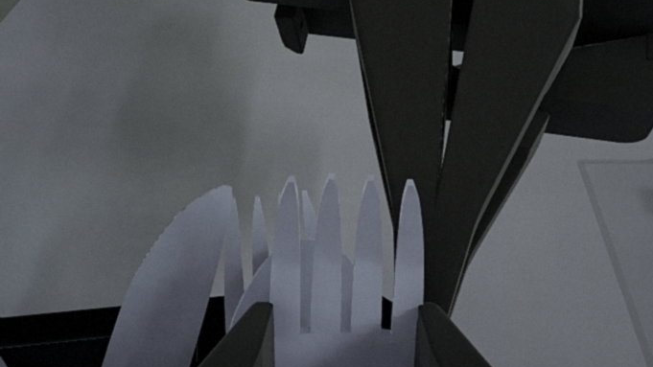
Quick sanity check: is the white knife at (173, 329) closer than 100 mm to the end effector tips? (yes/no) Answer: Yes
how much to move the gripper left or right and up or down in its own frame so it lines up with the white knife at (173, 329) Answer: Left by 37 mm, down by 29 mm
